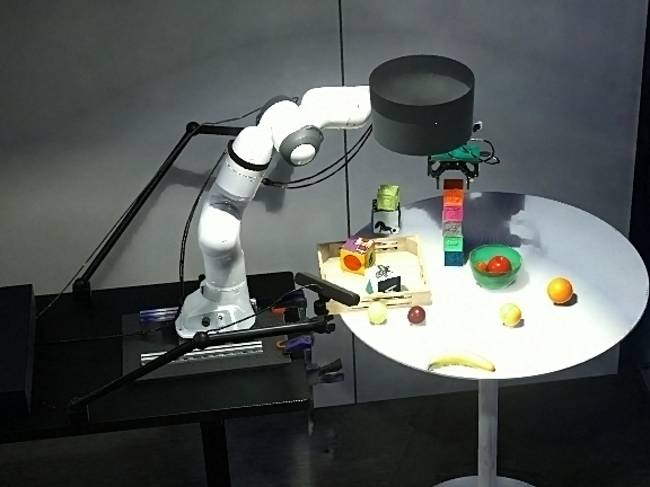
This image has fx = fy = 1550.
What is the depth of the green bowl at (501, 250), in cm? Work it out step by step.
True span ≈ 14.3 cm
Opposite edges: (470, 267), (521, 267)
Span in pixels = 521 − 470 = 51 px
Depth = focal length × true span ÷ span in pixels = 1550 × 14.3 ÷ 51 = 434.6 cm
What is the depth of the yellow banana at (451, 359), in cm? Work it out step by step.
True span ≈ 15.6 cm
Opposite edges: (430, 359), (488, 360)
Span in pixels = √((488 − 430)² + (360 − 359)²) = 58 px
Depth = focal length × true span ÷ span in pixels = 1550 × 15.6 ÷ 58 = 416.9 cm
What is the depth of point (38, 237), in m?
5.07
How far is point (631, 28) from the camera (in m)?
5.00
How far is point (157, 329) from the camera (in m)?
4.35
